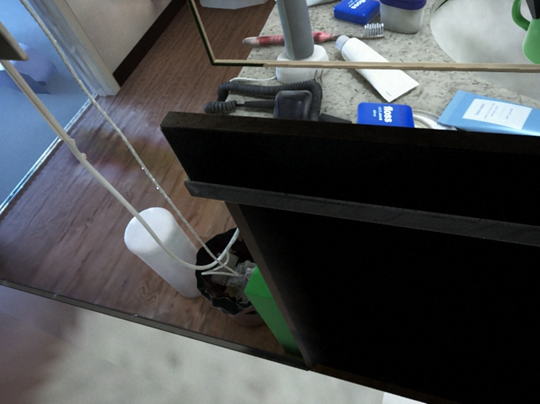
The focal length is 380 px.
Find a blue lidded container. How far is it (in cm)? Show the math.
Position in the image: (403, 8)
Edges: (380, 4), (426, 4)
Size in pixels = 426 − 380 = 46 px
Real size ≈ 5.3 cm
Distance = focal length × real size / size in pixels = 380 × 5.3 / 46 = 43.8 cm
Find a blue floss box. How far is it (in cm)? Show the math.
Position in the image: (357, 5)
Edges: (336, 5), (377, 14)
Size in pixels = √((377 − 336)² + (14 − 5)²) = 42 px
Real size ≈ 5.6 cm
Distance = focal length × real size / size in pixels = 380 × 5.6 / 42 = 50.7 cm
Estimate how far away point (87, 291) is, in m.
1.313
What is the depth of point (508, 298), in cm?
40.3
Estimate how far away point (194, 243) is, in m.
1.352
